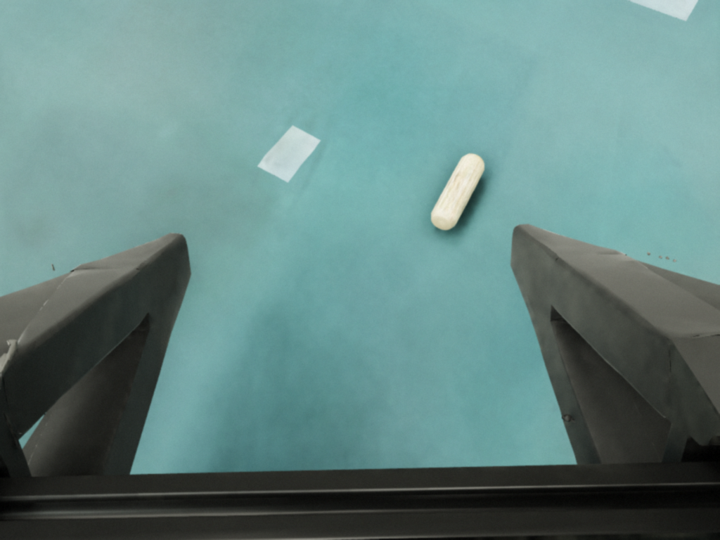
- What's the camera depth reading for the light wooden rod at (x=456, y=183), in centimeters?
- Roughly 22.0 cm.
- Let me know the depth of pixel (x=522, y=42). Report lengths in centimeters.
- Roughly 25.7 cm.
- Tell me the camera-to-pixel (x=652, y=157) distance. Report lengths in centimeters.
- Roughly 24.7 cm.
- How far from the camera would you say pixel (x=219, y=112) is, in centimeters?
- Roughly 22.3 cm.
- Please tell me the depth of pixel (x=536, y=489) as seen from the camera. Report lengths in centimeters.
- Roughly 9.0 cm.
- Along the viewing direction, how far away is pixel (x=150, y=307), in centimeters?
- Roughly 14.7 cm.
